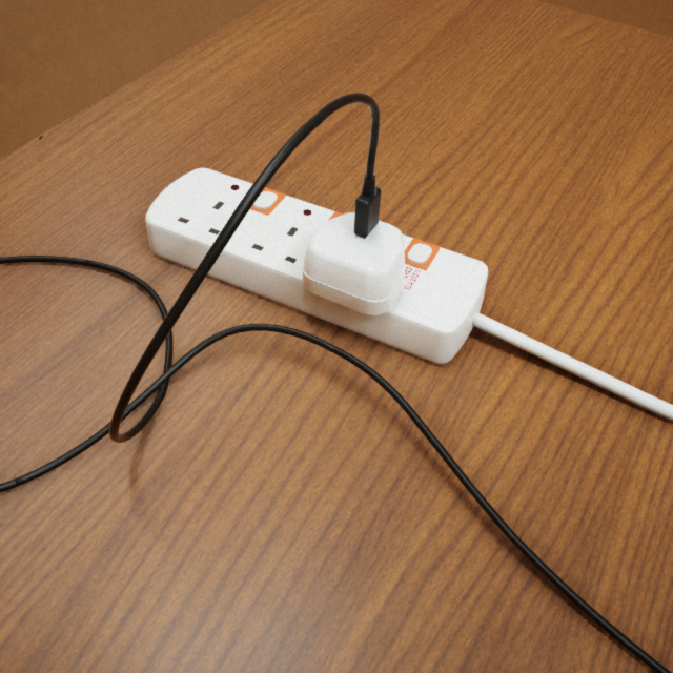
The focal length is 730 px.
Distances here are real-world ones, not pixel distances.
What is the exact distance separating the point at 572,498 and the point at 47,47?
1.504 feet

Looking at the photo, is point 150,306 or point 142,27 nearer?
point 150,306

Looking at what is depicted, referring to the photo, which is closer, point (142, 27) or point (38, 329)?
point (38, 329)

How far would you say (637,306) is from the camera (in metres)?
0.443

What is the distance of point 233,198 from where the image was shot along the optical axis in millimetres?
457

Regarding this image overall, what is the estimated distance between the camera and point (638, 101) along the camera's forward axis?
1.969ft

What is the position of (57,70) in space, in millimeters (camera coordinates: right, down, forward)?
(-204, -194, 535)

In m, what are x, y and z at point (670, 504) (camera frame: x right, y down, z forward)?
(0.162, 0.081, 0.355)

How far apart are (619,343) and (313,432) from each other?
18.7 cm

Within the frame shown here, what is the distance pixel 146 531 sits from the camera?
0.338 metres

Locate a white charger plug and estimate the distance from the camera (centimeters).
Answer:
(379, 258), 37.9 centimeters

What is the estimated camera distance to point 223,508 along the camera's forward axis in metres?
0.347

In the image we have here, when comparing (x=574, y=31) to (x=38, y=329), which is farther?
(x=574, y=31)

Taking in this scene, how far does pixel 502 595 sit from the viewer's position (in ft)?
1.057

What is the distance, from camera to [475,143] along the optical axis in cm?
55.4

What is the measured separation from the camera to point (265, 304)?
0.436 m

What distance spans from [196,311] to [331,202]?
13.2 centimetres

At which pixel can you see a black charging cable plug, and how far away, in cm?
(367, 223), 38.0 cm

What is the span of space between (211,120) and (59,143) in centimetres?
11.4
